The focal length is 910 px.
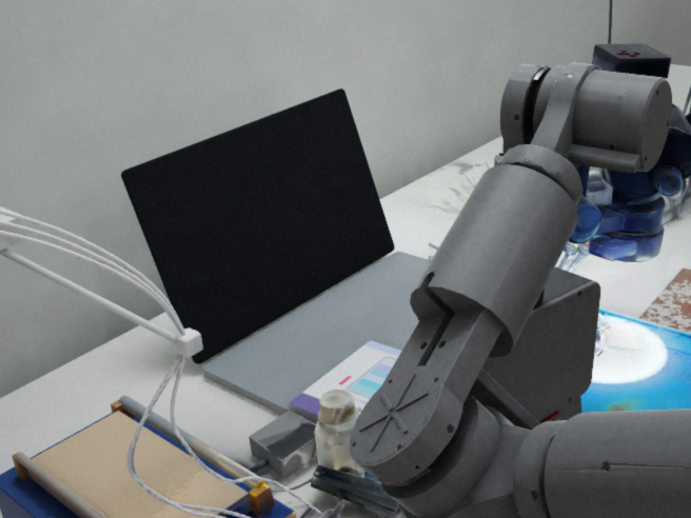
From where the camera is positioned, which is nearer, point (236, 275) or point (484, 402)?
point (484, 402)

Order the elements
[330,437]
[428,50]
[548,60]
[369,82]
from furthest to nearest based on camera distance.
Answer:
[548,60], [428,50], [369,82], [330,437]

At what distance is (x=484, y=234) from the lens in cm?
56.6

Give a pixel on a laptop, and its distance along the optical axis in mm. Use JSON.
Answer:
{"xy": [242, 192], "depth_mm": 1348}

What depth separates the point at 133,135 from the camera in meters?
1.38

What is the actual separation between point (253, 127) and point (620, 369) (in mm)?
632

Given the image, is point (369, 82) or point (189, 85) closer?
point (189, 85)

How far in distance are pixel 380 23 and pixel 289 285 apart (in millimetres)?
617

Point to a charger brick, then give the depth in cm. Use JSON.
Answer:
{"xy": [295, 442], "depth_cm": 108.3}

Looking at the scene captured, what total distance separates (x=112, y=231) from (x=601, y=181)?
0.73 metres

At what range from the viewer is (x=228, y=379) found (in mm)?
1241

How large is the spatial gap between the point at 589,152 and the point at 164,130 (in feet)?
3.02

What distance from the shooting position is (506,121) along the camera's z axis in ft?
2.16

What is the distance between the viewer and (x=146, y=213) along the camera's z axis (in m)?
1.24

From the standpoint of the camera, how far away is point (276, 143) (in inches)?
55.00

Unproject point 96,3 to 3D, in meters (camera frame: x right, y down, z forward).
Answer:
(-0.347, -0.356, 1.280)

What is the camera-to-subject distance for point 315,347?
1.29m

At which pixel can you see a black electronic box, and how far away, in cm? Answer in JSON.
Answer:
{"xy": [378, 498], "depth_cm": 99.2}

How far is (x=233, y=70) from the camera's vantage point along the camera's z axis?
149.3cm

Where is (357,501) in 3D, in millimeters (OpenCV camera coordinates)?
(13, 267, 997)
